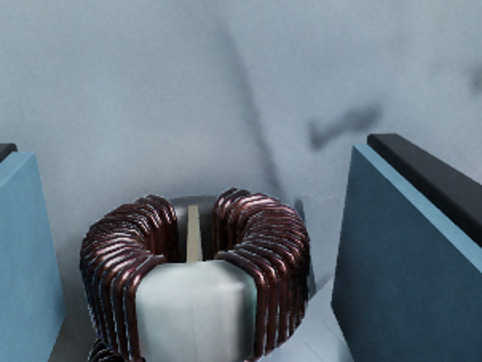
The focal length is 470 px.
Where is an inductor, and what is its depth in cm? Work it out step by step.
Pixel: (179, 267)
Edge pixels: (84, 290), (309, 272)
Span in the image = √((309 − 84)² + (290 − 272)²) = 226 px
True span ≈ 3.3 cm
Depth = focal length × true span / span in the image = 470 × 3.3 / 226 = 6.9 cm
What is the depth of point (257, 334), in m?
0.07
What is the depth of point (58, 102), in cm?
8.4
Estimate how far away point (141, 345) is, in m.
0.07
